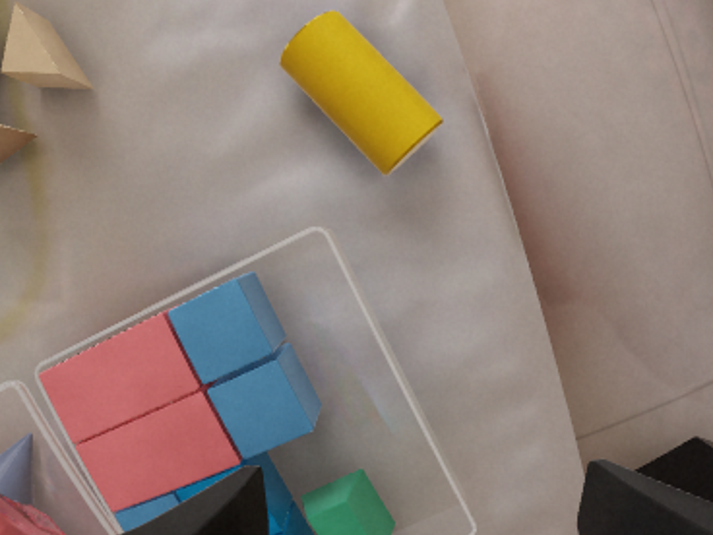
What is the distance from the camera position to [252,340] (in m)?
0.137

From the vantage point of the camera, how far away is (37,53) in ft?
0.448

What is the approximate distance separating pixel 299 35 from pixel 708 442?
1.859ft

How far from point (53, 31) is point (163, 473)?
0.407ft

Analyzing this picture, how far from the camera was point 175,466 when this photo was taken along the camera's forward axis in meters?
0.140

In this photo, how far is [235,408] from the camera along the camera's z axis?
138mm

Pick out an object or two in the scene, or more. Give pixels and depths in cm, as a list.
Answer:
- wedge block (28,33): 13.6 cm
- yellow cylinder block (357,92): 13.4 cm

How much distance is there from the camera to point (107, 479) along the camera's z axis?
14.2cm

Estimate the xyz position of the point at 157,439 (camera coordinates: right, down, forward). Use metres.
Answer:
(-0.048, 0.042, 0.140)

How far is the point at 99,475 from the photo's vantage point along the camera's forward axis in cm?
14.2

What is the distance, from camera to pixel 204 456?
0.140 metres

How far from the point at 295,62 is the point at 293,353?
0.234ft

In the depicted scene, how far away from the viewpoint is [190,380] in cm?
13.8

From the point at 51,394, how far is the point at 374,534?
0.089 metres

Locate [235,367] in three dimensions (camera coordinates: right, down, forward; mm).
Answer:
(-28, 23, 138)
